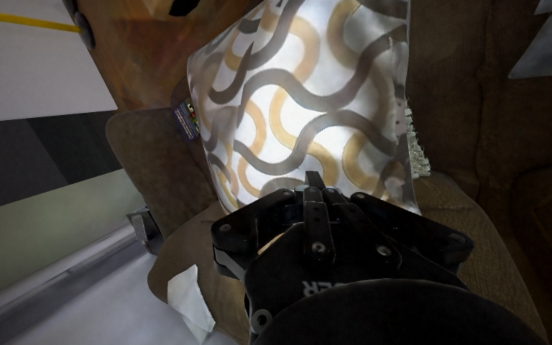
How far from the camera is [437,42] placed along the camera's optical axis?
0.358 metres

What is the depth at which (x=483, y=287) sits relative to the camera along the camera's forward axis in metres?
0.250

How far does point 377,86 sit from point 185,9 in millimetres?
485

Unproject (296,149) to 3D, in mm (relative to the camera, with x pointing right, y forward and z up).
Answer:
(31, 271, 35)

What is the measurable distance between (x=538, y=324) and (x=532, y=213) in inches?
8.20

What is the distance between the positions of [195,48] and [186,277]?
1.445m

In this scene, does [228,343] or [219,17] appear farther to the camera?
[219,17]

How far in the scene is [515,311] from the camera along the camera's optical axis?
9.19 inches

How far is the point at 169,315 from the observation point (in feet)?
2.729

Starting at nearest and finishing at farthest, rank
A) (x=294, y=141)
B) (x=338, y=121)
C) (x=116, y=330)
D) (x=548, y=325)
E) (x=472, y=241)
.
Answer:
(x=472, y=241) < (x=338, y=121) < (x=294, y=141) < (x=548, y=325) < (x=116, y=330)

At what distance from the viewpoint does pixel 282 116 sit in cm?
26.8

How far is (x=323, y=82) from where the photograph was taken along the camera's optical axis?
0.777 feet

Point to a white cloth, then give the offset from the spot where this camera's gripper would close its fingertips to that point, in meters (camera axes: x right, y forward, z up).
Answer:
(190,310), offset (-0.318, 0.422, -0.449)

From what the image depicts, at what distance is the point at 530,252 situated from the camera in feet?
1.169

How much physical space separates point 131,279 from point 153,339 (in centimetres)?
79.1

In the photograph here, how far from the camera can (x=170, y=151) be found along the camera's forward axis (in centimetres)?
90.9

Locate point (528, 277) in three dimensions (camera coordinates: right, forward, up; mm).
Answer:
(539, 380, -223)

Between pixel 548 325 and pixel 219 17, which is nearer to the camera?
pixel 548 325
